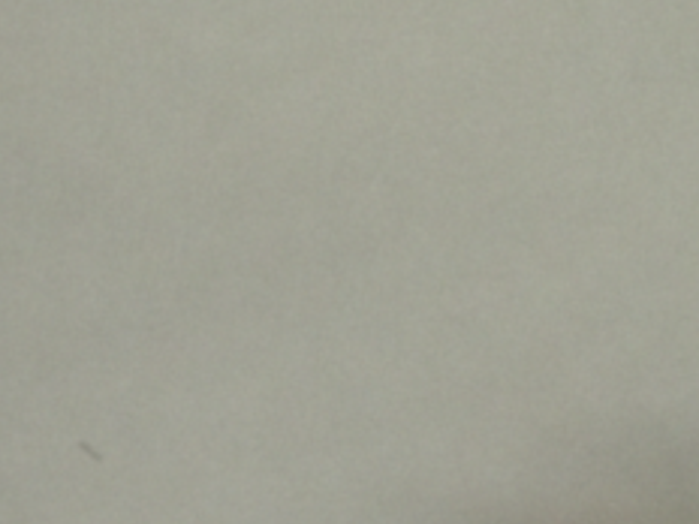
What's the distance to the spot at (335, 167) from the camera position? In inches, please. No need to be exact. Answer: About 6 inches
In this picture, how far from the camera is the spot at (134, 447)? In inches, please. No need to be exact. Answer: About 5 inches
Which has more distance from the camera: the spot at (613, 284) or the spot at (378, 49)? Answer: The spot at (378, 49)
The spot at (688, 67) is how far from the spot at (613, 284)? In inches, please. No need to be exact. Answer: About 2 inches
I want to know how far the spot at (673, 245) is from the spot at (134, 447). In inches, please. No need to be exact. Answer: About 4 inches
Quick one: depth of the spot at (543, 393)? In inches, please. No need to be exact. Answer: About 4 inches
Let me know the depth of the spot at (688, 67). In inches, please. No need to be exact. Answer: About 5 inches
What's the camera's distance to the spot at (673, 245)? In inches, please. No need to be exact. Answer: About 5 inches
